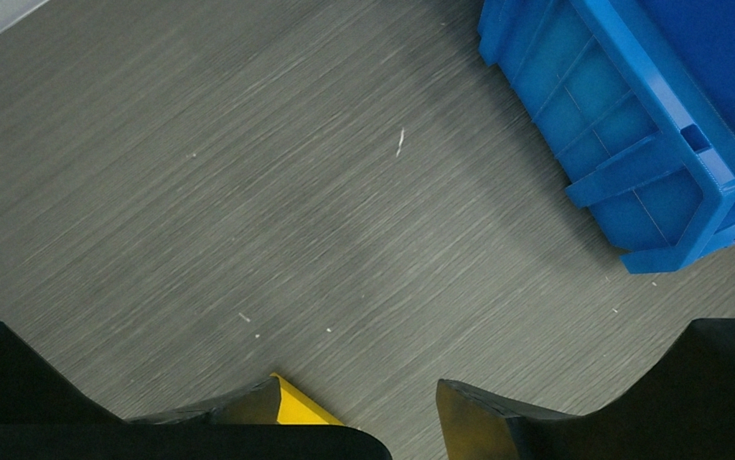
> would 8 centimetres of forward travel leave the gripper short of the point at (x=185, y=320)
(Y/N)
Y
> if the hand moves 9.4 centimetres straight ahead, does it still fall short of the point at (x=319, y=116)
(Y/N)
Y
> Report the horizontal and vertical correction that brings the gripper in line with the point at (x=709, y=45). In cm, please.
25.0 centimetres right, 11.5 centimetres up
> Lateral offset direction of the point at (x=185, y=320) relative to the TCP: left or right?
left
> Check whether the end effector's approach axis comes within 4 centimetres of the point at (x=319, y=116). (Y/N)
N
> If I'm looking through this camera, how far away is the point at (x=709, y=45), in cm?
25.4 centimetres
